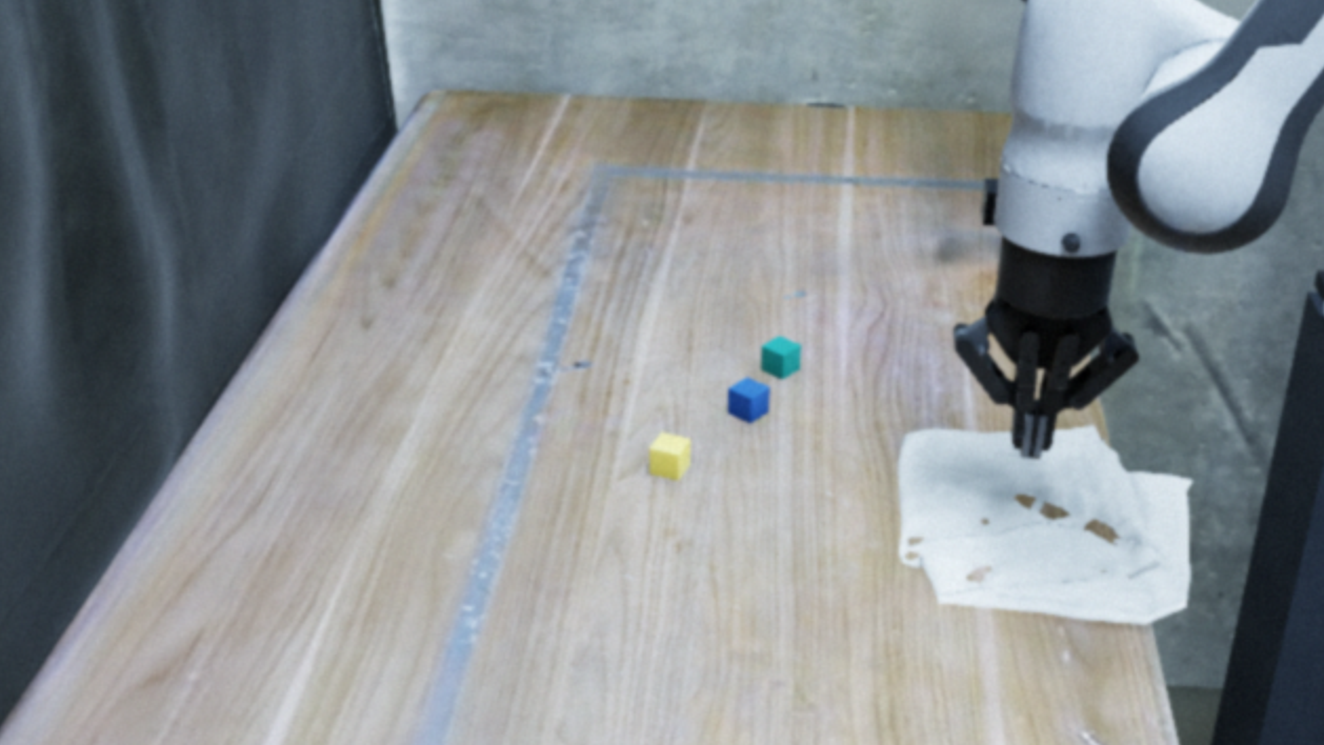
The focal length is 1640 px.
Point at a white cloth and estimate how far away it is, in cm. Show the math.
Position in the image: (986, 468)
Endpoints: (901, 520), (1188, 526)
Apparent span = √((1188 - 901)² + (526 - 520)²) = 287 px
Physical span ≈ 21.5 cm
Depth = focal length × physical span / apparent span = 1640 × 21.5 / 287 = 122.9 cm
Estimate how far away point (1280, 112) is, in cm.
87.2
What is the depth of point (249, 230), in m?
1.442
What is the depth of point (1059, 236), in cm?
103.1
